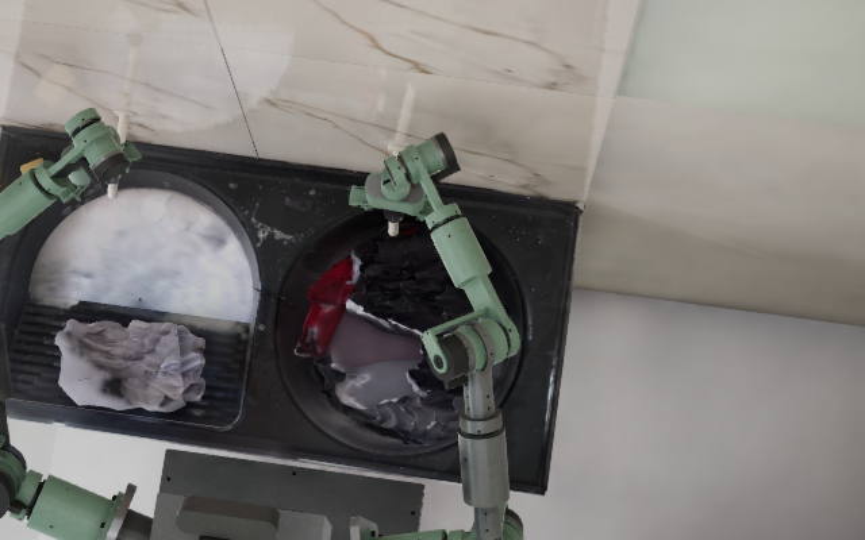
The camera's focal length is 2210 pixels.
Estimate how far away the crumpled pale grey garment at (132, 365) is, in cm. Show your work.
True span: about 26.1 cm
Endpoints: (61, 364), (203, 367)
Span in the image = sqrt((203 - 61)^2 + (367 - 364)^2) = 142 px
Distance from the camera = focal length * true span / span in the image = 2210 * 26.1 / 142 = 406.2 cm
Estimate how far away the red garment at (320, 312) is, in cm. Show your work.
True span: about 20.8 cm
Endpoints: (301, 356), (347, 256)
Span in the image = sqrt((347 - 301)^2 + (356 - 256)^2) = 110 px
Distance from the camera = focal length * true span / span in the image = 2210 * 20.8 / 110 = 417.9 cm
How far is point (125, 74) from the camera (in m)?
3.641
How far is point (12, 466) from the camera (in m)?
3.577
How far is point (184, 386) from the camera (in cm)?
402.9
